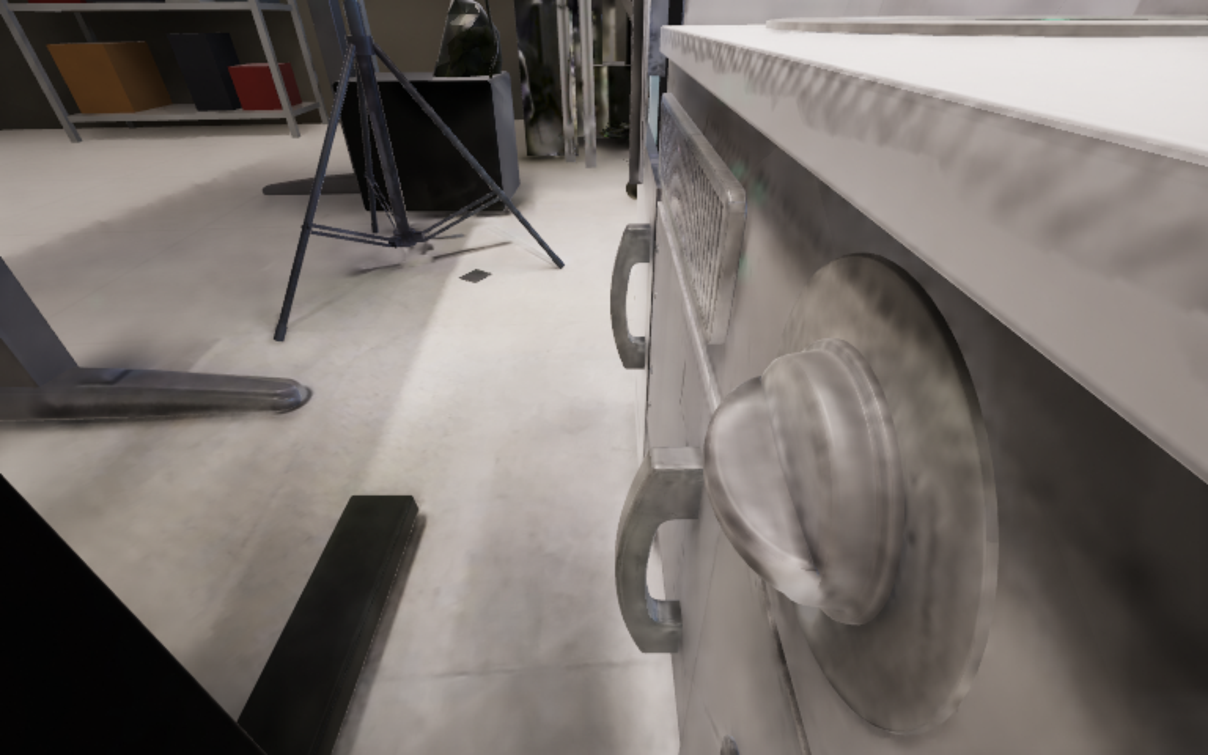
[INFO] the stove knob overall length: 3.4 cm
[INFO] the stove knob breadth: 2.3 cm
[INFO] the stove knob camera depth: 6.6 cm
